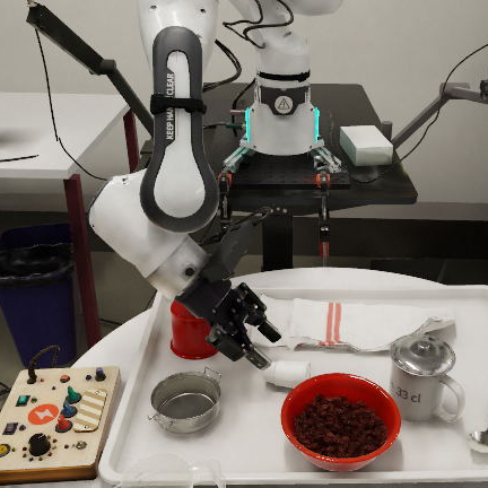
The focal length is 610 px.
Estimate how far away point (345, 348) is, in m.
1.037
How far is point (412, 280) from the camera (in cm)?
124.5
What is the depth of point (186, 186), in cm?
76.3
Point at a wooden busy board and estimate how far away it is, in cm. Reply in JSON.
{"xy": [62, 414], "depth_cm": 85.7}
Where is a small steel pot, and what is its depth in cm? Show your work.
Location: (180, 415)
Endpoints: (150, 398), (219, 402)
Size in pixels = sqrt((219 - 150)^2 + (402 - 398)^2) = 69 px
True size: about 10.0 cm
Distance = focal length * true size / size in pixels = 610 * 10.0 / 69 = 88.4 cm
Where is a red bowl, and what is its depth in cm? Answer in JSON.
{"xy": [330, 384], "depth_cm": 89.5}
